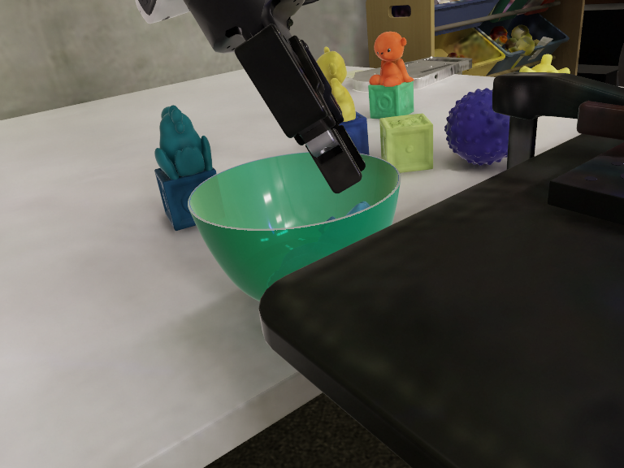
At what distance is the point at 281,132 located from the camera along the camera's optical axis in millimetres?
837

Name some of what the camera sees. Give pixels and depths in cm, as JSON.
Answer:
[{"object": "light green block", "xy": [402, 147], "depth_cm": 59.3}, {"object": "orange toy", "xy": [392, 53], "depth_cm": 78.7}, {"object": "teal toy", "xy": [192, 157], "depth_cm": 50.1}]

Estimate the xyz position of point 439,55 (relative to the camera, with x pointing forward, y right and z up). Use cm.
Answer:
(197.6, 48.7, 68.3)

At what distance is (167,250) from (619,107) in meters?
0.38

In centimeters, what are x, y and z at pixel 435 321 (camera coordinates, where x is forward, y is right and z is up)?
(17.8, 4.3, -3.0)

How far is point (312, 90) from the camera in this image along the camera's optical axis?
293mm

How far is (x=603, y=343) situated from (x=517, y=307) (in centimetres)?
2.9

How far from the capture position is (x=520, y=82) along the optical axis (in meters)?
0.30

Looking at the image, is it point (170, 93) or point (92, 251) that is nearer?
point (92, 251)

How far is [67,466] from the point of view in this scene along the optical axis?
0.27 m

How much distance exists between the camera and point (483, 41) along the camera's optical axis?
6.139 feet

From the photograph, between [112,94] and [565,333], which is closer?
[565,333]

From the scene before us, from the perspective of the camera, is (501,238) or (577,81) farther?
(577,81)

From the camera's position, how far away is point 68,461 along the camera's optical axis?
0.895 ft

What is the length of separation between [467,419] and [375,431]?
1.07 inches

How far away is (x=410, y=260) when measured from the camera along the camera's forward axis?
0.711 ft

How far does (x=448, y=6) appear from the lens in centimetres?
158.7

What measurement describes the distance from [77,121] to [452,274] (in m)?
1.09
